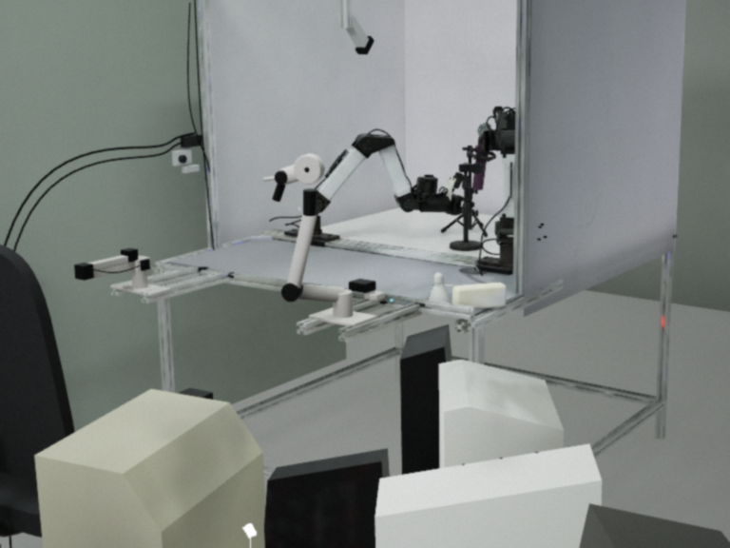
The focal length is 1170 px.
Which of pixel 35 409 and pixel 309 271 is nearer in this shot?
pixel 35 409

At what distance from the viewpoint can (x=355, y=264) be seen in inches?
145.42

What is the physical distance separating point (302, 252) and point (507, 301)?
2.125 feet

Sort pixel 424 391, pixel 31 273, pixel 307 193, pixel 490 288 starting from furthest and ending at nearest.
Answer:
pixel 490 288 > pixel 307 193 > pixel 424 391 > pixel 31 273

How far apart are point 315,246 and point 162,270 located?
53.1 centimetres

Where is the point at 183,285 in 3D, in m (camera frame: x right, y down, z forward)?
(-0.531, 0.035, 3.441)

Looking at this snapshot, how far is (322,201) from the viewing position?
4.009 metres

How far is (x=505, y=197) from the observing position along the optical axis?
3522mm

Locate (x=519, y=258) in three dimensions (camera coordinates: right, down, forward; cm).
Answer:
(42.7, -4.3, 324.2)

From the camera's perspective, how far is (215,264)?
3.741 meters

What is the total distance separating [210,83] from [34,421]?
5.349 feet

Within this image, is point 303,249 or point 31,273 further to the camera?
point 303,249

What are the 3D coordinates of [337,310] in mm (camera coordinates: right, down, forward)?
(-69, 94, 3006)

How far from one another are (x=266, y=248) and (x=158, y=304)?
16.32 inches

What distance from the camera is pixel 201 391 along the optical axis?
2.764 meters

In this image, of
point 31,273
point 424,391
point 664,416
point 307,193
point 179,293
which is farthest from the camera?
point 664,416

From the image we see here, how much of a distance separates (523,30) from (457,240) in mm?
1108

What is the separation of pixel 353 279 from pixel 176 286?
52.1 cm

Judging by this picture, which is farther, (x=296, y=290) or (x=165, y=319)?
(x=165, y=319)

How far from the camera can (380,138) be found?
3.983 meters

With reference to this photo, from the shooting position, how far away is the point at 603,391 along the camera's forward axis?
4380 mm

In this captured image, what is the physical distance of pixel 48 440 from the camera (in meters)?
2.530

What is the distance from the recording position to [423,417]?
8.554 ft
